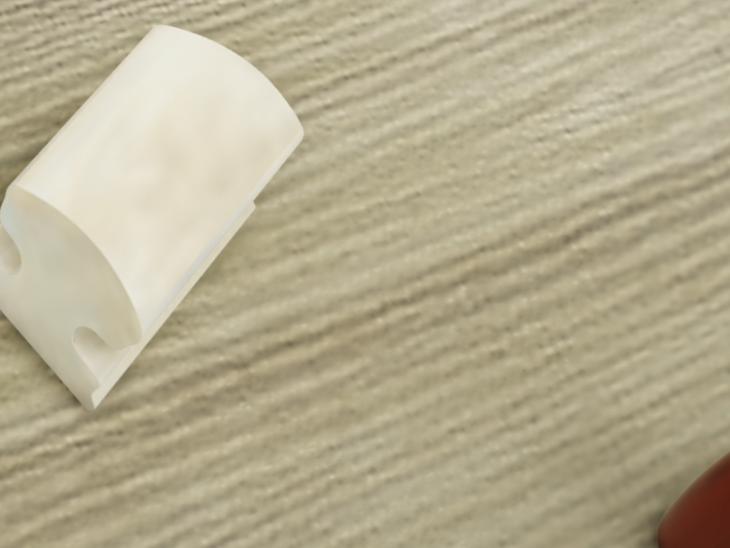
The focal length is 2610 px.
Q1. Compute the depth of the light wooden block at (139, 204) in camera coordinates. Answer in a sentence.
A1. Along the camera's viewing axis, the light wooden block at (139, 204) is 40.8 centimetres out.

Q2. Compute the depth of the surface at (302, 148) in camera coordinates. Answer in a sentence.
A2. Along the camera's viewing axis, the surface at (302, 148) is 46.8 centimetres out.

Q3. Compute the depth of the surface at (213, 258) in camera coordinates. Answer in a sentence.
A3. Along the camera's viewing axis, the surface at (213, 258) is 44.4 centimetres out.

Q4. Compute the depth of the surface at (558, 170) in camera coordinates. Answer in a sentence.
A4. Along the camera's viewing axis, the surface at (558, 170) is 49.1 centimetres out.

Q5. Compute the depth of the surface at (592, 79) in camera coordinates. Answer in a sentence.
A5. Along the camera's viewing axis, the surface at (592, 79) is 50.7 centimetres out.

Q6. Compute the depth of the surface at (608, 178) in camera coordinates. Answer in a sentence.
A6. Along the camera's viewing axis, the surface at (608, 178) is 49.5 centimetres out.

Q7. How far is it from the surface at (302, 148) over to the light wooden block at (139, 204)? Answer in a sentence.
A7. Going straight from the surface at (302, 148) to the light wooden block at (139, 204) covers 6.5 centimetres.

